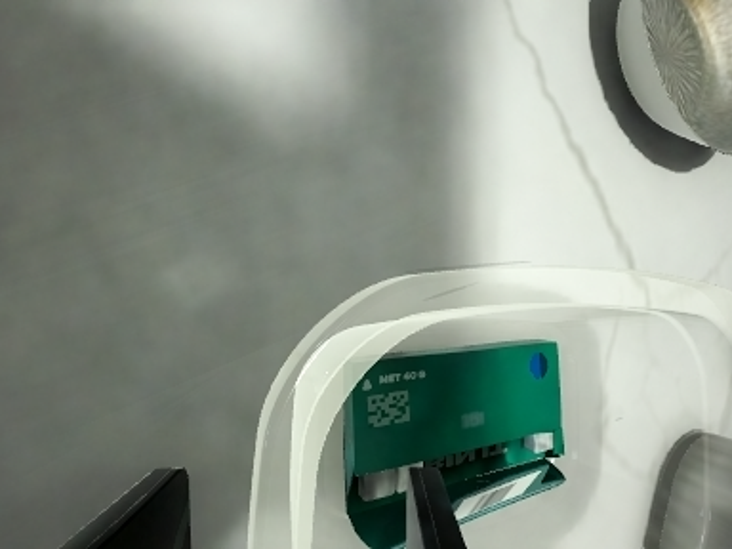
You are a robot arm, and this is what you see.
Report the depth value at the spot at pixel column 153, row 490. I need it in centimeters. approximately 6.2 cm
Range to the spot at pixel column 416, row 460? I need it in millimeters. approximately 121 mm
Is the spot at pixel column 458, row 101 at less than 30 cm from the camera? yes
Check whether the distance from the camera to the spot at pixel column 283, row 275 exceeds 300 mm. no
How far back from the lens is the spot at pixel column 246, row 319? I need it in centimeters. approximately 11.7 cm
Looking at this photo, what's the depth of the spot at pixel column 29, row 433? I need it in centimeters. approximately 9.6 cm
